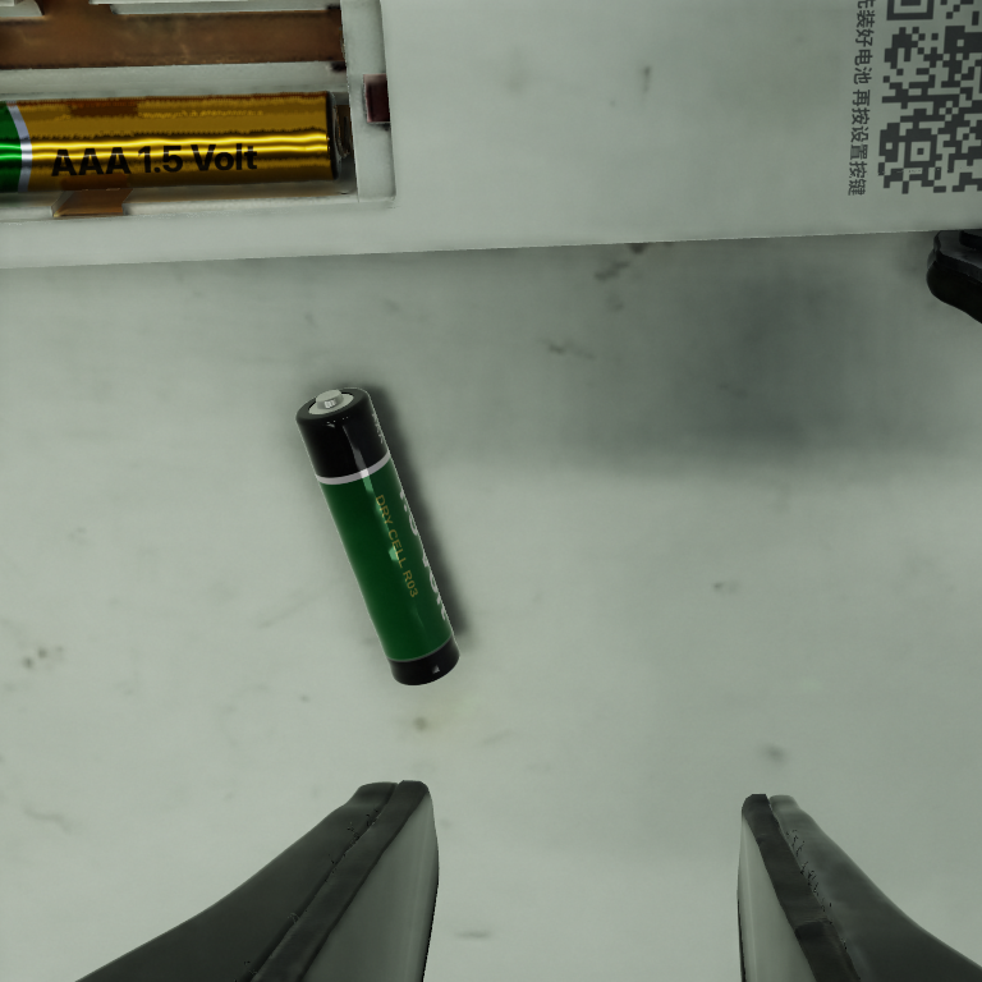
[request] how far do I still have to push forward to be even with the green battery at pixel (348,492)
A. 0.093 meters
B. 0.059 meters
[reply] B
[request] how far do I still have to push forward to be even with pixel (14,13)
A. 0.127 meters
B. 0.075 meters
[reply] B
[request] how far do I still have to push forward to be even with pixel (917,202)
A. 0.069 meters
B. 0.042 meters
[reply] A
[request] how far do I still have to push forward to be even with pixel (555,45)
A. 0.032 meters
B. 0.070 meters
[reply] B
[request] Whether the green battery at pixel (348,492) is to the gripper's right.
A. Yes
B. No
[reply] B
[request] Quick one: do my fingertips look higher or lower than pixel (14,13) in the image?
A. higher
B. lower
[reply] B
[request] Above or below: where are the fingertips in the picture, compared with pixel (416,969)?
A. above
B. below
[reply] A
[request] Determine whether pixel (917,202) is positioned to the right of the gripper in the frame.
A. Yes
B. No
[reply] A
